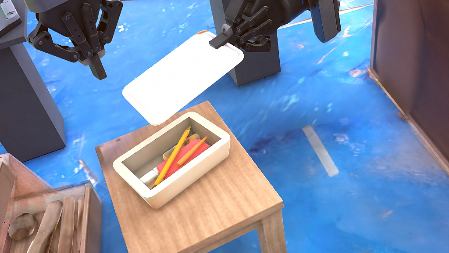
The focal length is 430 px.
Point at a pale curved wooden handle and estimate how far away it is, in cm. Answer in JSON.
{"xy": [46, 223], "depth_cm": 82.9}
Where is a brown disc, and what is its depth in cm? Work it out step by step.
Position in the image: (17, 227)
Edges: (17, 216), (28, 237)
Apparent size = sqrt((28 - 17)^2 + (237 - 216)^2) = 24 px
True size: about 4.8 cm
Distance = focal length * true size / apparent size = 430 * 4.8 / 24 = 86.0 cm
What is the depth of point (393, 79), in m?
1.028
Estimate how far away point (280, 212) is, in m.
0.648
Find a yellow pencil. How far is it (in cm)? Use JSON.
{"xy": [162, 172], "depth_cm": 66.5}
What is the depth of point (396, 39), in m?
0.961
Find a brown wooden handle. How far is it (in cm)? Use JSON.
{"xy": [63, 240], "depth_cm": 81.5}
